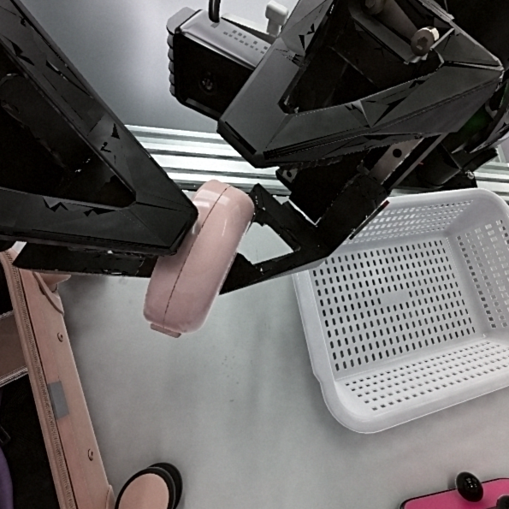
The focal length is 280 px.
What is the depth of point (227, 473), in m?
0.346
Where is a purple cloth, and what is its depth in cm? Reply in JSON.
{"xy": [2, 482], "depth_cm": 28.3}
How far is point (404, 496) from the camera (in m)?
0.379
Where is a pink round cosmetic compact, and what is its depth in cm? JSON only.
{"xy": [176, 313], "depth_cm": 8.5}
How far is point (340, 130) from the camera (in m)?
0.070
